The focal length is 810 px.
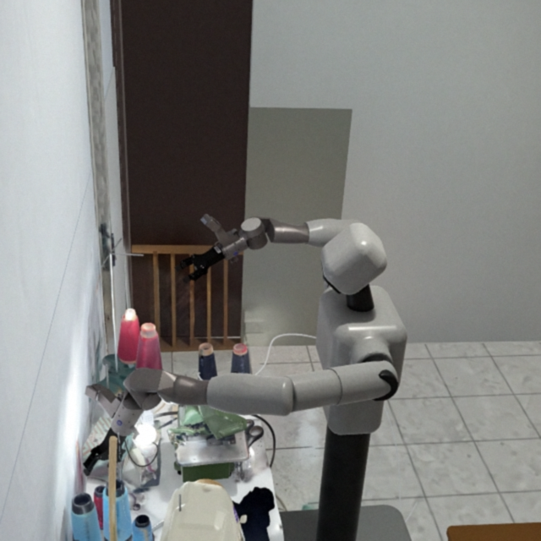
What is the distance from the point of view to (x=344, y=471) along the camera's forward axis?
235.0cm

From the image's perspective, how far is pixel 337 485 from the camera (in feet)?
7.816

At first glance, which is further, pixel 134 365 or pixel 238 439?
pixel 134 365

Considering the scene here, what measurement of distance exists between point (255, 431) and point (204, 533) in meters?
0.740

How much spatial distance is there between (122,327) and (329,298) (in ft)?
2.223

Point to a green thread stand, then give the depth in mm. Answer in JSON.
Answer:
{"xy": [114, 371], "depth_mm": 2467}

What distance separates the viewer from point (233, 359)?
8.189 feet

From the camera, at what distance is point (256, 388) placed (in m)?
1.804

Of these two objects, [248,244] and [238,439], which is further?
[248,244]

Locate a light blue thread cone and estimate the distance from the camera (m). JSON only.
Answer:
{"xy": [88, 517], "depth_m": 1.898}

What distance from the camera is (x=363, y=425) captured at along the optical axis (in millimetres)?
2235

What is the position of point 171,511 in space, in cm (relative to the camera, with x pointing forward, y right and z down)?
(177.1, -21.8, 53.1)

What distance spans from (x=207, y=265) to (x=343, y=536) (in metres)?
0.933

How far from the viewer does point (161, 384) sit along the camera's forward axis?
1.853m

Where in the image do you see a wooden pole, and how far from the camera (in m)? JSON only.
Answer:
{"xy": [112, 467], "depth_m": 1.743}

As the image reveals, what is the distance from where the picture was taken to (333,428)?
2.243 metres

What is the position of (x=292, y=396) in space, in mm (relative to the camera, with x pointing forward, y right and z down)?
(1809, 48, 282)

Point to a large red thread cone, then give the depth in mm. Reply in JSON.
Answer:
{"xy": [146, 342], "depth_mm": 2368}

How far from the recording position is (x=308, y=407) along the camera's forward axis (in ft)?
6.046

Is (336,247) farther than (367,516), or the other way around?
(367,516)

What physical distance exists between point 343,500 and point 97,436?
0.756 m
